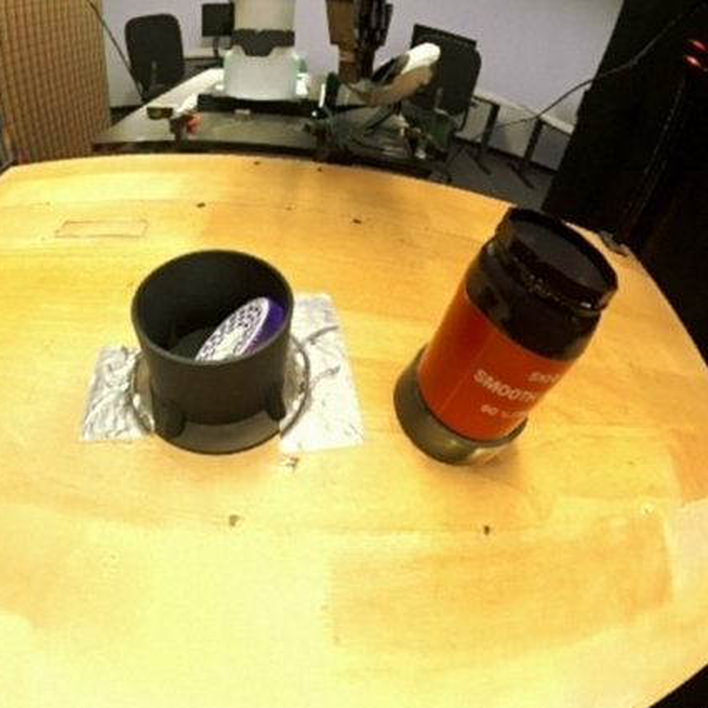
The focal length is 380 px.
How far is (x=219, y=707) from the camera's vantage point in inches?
4.23

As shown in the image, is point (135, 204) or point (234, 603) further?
point (135, 204)

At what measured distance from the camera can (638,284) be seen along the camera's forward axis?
470 mm

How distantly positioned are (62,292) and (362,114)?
0.777 metres

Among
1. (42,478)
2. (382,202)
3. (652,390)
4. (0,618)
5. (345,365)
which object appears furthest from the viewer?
(382,202)

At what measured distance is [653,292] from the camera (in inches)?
18.61

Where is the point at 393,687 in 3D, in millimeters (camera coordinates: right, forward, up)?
(28, 130, -154)

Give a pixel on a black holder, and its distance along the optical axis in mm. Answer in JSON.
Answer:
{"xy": [184, 400], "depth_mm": 169}

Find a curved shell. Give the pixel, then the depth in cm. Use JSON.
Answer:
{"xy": [400, 82], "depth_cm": 52.6}

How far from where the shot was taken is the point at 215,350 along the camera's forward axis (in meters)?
0.200

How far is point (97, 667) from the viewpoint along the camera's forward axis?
10.1 centimetres

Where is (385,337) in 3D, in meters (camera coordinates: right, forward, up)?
(0.023, 0.271, 0.012)

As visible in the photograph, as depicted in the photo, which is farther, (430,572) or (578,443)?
(578,443)

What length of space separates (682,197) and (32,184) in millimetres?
982

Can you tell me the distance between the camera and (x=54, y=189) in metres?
0.335

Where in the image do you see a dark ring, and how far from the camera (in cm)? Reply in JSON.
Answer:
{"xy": [418, 422], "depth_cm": 21.2}

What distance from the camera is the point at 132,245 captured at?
28.4cm

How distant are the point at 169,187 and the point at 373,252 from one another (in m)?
0.241

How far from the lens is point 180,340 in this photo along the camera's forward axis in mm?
226

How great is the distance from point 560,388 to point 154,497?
0.295 meters
